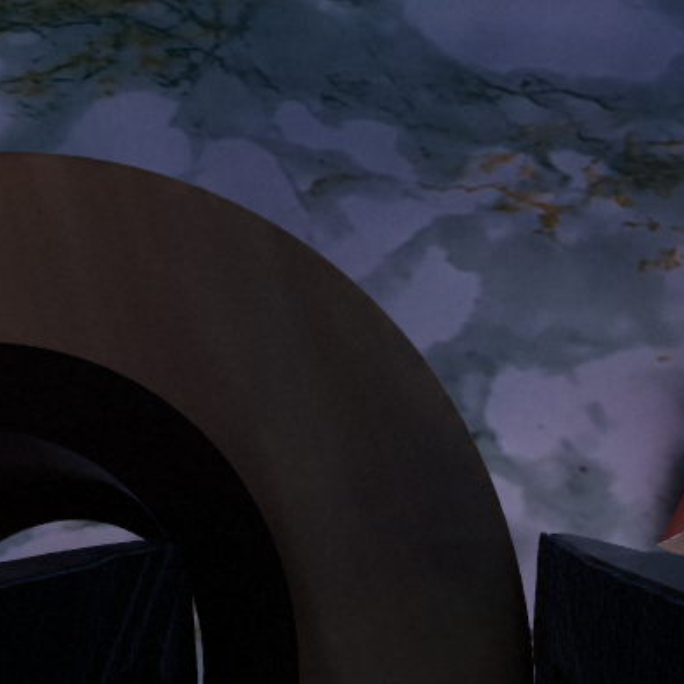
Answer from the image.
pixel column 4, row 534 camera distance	10.0 cm
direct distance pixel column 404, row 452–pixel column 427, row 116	19.2 cm
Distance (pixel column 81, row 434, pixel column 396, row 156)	18.5 cm
